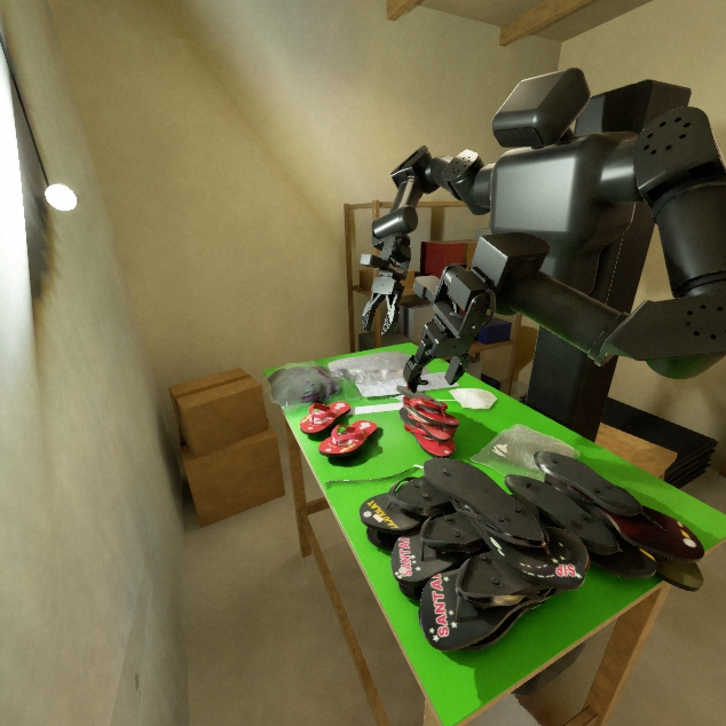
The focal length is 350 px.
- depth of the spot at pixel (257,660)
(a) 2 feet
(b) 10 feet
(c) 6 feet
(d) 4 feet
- d
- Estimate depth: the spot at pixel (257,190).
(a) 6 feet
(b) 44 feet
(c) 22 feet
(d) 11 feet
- a
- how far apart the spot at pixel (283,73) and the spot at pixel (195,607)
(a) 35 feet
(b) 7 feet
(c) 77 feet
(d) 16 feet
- b
